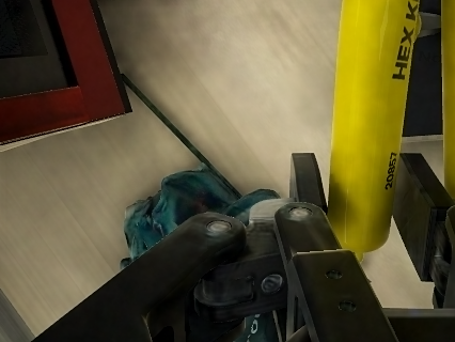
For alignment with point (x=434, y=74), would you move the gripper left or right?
Point (x=434, y=74)? right.

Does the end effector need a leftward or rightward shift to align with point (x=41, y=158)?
I'd say left.

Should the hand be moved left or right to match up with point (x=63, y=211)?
From what I can see, left.

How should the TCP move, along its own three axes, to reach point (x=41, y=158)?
Go 0.212 m to the left, 0.107 m down and 0.274 m forward.

